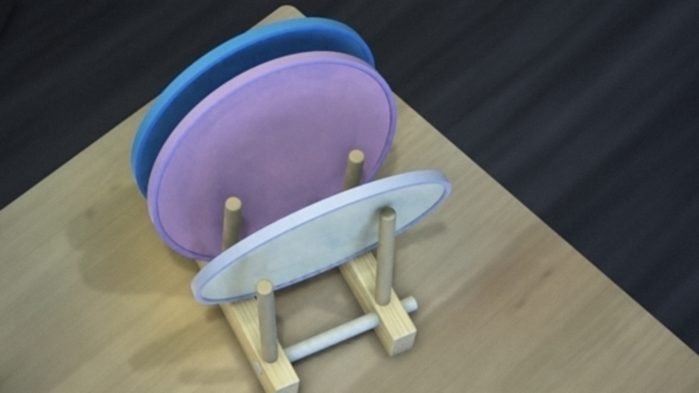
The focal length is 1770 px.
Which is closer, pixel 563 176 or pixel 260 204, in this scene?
pixel 260 204

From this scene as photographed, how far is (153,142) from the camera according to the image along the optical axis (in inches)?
29.62

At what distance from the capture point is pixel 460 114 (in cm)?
198.2

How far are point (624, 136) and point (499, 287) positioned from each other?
3.894 ft

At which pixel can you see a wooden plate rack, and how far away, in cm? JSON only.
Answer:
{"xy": [256, 321], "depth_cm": 78.8}

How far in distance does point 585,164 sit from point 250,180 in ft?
4.028

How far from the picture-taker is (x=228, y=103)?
2.384ft

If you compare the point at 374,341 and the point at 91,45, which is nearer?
the point at 374,341

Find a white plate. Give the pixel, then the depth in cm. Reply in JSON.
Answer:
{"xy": [295, 244], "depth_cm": 74.9}

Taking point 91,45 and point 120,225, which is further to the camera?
point 91,45

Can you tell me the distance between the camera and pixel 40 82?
1951mm

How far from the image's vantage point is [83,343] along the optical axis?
31.29 inches

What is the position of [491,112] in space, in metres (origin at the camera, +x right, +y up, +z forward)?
(0.160, 0.095, 1.987)

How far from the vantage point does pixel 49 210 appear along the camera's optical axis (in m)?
0.829

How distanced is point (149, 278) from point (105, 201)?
1.84 inches

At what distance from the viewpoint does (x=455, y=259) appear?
0.836 meters

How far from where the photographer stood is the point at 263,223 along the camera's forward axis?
79.9 cm

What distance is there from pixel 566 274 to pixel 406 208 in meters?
0.106

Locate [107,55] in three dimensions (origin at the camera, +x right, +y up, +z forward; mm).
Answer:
(-271, 157, 1978)
